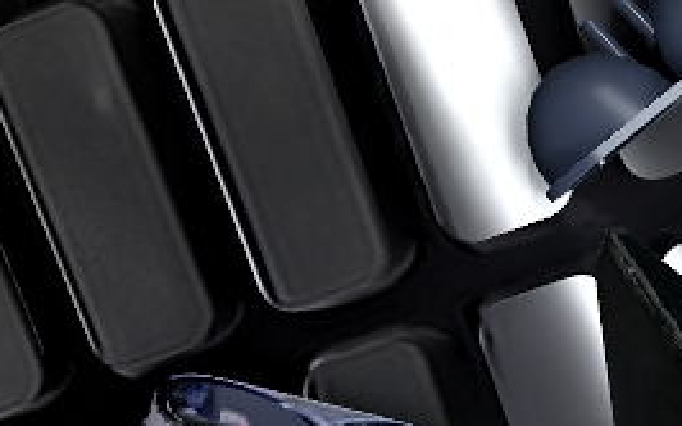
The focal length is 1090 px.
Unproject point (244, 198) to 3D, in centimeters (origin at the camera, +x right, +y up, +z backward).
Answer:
(-1.6, 0.2, -18.2)

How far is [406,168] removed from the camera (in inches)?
7.41

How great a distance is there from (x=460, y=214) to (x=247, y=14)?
1.91 inches

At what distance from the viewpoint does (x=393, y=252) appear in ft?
0.628

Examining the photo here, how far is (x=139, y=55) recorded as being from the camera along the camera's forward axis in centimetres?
18.0

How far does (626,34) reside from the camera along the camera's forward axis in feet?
0.591

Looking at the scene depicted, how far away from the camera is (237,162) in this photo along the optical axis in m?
0.180

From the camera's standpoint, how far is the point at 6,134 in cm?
18.1

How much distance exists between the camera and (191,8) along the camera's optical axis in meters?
0.173

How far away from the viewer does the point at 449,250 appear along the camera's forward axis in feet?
0.631

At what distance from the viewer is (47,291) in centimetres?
18.8

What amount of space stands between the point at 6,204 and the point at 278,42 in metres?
0.055

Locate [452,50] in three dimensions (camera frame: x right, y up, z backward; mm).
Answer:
(18, 27, -179)

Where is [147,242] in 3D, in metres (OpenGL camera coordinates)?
(-0.033, -0.005, -0.182)
